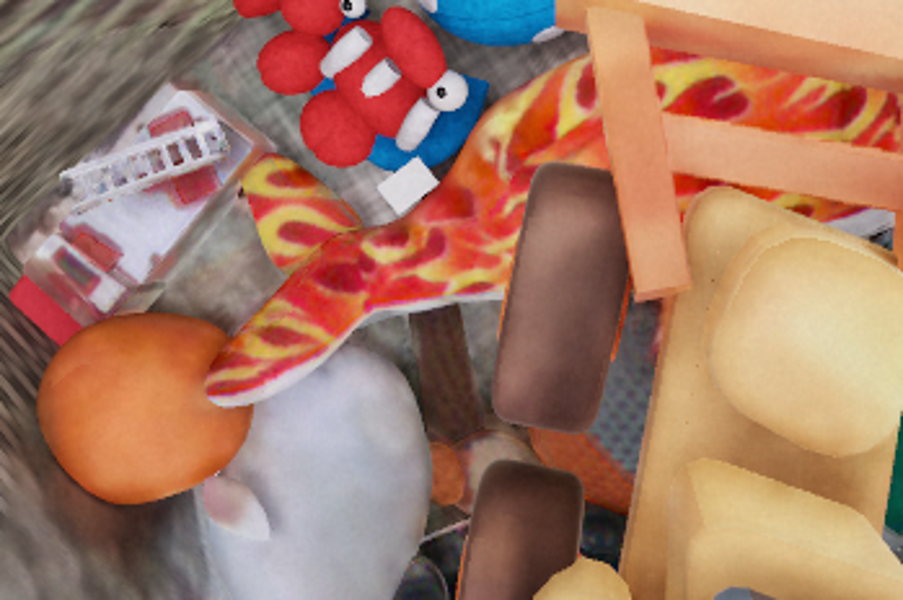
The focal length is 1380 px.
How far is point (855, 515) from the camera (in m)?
0.16
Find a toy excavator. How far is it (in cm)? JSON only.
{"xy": [769, 596], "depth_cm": 13.7}
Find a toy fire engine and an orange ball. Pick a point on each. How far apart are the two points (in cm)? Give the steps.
Toy fire engine: pixel (213, 148), depth ≈ 53.6 cm
Orange ball: pixel (151, 446), depth ≈ 50.5 cm
Offset across the image ≈ 11.2 cm
Depth offset = 53.6 - 50.5 = 3.1 cm
Straight-line distance = sqrt(offset across the image^2 + depth offset^2) = sqrt(11.2^2 + 3.1^2) = 11.6 cm
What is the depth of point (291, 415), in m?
0.53
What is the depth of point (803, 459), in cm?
16.8
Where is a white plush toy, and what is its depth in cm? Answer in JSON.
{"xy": [360, 438], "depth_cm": 51.4}
